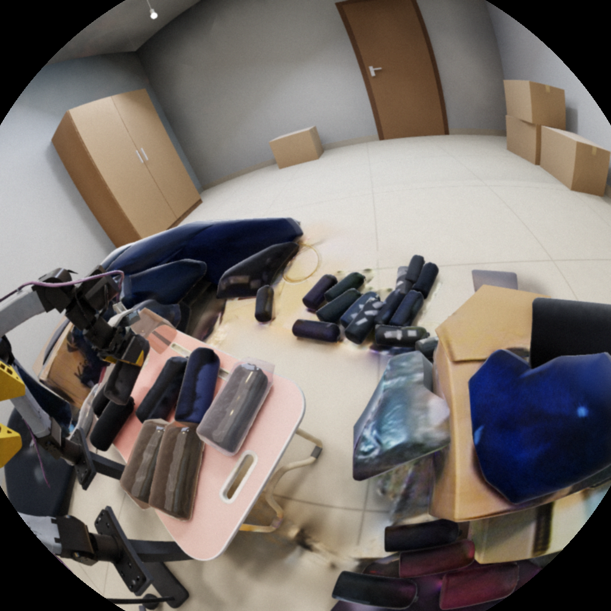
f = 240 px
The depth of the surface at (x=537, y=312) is 31.5 centimetres.
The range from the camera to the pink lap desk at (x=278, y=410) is 38.7 centimetres.
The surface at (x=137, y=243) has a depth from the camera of 89.1 centimetres.
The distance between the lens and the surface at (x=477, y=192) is 113.6 centimetres.
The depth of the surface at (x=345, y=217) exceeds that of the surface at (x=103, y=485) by 75.3 centimetres.
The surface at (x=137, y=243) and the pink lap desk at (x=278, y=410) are 97.9 centimetres apart.
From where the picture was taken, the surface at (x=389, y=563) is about 27.2 centimetres away.
